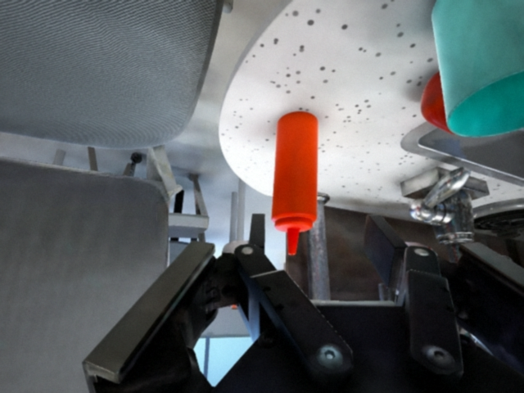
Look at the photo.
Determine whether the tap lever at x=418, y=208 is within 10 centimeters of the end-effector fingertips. no
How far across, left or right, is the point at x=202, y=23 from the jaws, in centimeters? The left-right offset of the point at x=202, y=23 with respect to the end effector is 8.4 centimeters to the left.
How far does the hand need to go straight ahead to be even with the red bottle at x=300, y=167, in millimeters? The approach depth from the fingertips to the red bottle at x=300, y=167 is about 62 millimeters.
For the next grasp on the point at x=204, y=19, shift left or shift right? Relative to my fingers, the point at x=204, y=19 is on my left.
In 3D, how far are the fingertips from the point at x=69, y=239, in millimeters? Right now, the point at x=69, y=239 is 399 millimeters from the gripper tips.
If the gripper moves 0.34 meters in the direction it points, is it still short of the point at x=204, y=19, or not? no
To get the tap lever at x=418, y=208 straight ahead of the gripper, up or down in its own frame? In the gripper's own frame, the vertical direction toward the tap lever at x=418, y=208 is down.
